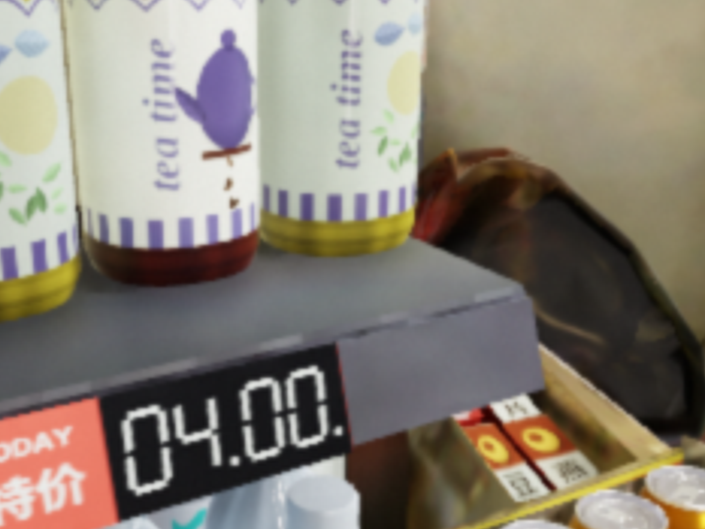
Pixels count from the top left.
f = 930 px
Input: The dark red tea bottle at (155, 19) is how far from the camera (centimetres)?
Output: About 26.9 cm.
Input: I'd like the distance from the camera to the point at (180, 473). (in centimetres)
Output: About 23.5 cm.
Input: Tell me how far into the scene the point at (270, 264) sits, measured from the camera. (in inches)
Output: About 12.7 in.
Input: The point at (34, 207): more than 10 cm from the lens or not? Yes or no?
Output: Yes.
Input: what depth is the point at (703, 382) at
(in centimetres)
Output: About 124.4 cm.
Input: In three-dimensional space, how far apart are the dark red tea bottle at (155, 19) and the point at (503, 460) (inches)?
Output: About 22.1 in.
